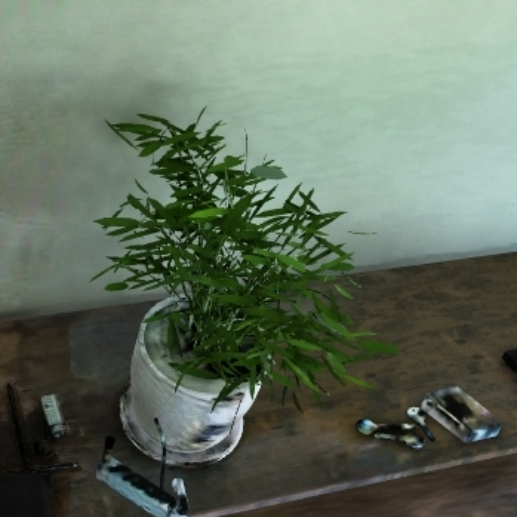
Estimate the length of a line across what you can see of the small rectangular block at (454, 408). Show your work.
Real size ≈ 10.3 cm
Opposite edges: (433, 392), (489, 436)
Size in the image = sqrt((489 - 433)^2 + (436 - 392)^2) = 71 px
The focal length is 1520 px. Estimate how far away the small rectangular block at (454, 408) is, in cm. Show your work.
Depth = focal length * real size / size in the image = 1520 * 10.3 / 71 = 220.5 cm
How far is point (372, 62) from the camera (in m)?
2.005
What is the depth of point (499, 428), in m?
2.193
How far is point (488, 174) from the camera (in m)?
2.315
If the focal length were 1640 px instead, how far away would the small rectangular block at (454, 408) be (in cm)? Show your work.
Depth = focal length * real size / size in the image = 1640 * 10.3 / 71 = 237.9 cm
